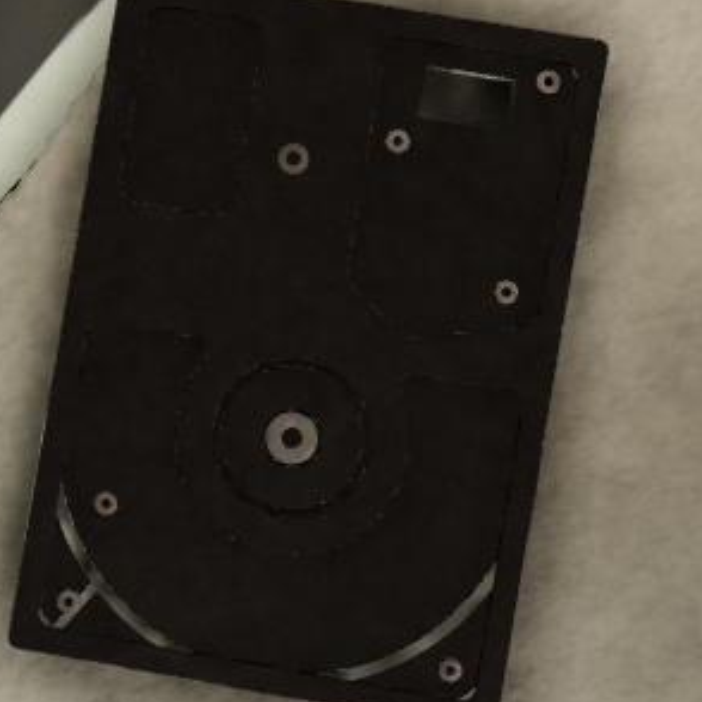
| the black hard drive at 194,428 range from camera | 0.15 m |
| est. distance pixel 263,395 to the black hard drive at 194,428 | 0.01 m |
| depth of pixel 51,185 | 0.16 m |
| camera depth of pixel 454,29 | 0.15 m |
